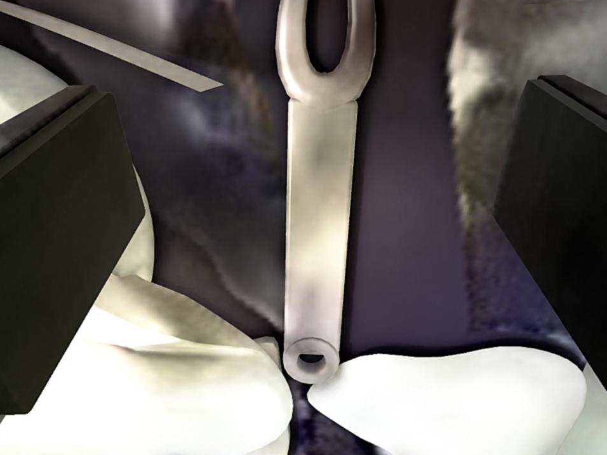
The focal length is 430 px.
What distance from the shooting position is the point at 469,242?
0.140 metres

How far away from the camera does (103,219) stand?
2.48 inches

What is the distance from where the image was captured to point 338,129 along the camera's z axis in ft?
0.399

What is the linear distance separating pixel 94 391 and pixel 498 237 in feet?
0.426

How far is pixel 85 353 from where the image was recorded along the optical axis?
11.3cm

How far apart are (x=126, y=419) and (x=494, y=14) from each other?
0.506 feet

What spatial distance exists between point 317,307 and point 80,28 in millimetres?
105

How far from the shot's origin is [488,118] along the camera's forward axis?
125 millimetres

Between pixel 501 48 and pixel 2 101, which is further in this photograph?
pixel 501 48

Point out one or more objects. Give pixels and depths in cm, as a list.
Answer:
- white rag [473, 419]: 15.3 cm
- steel spanner [312, 172]: 12.6 cm

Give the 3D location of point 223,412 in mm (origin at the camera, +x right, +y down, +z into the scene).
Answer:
(-24, 56, 129)

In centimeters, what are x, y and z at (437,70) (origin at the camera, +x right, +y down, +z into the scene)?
(3.8, -4.4, 12.1)

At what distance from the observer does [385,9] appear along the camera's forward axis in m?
0.115

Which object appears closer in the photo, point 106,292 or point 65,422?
point 106,292

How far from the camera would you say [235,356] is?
0.443 feet

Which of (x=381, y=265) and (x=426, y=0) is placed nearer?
(x=426, y=0)

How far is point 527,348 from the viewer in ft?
0.487

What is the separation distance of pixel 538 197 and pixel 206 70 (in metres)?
0.095
